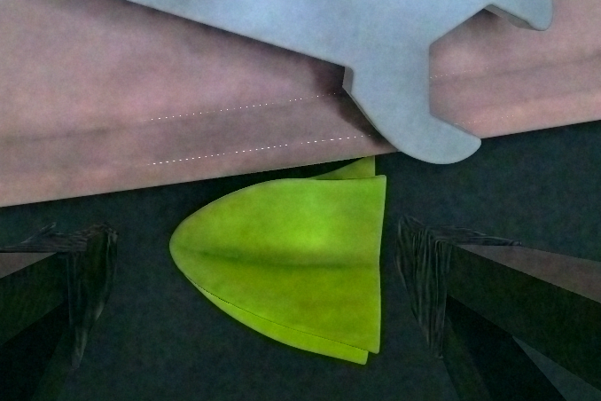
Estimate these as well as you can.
> Point [139, 61] is on the left or the right of the end effector?
Easy: left.
> To get my fingers lined up with point [599, 53], which way and how far do I move sideways, in inches? Round it.
Just about 3 in to the right.
> Looking at the image, how far left or right of the fingertips is point [503, 29], in inches? Round it.
Just about 2 in to the right.
> For the hand to aim right at point [599, 53], up or down according to its camera?
The answer is up.
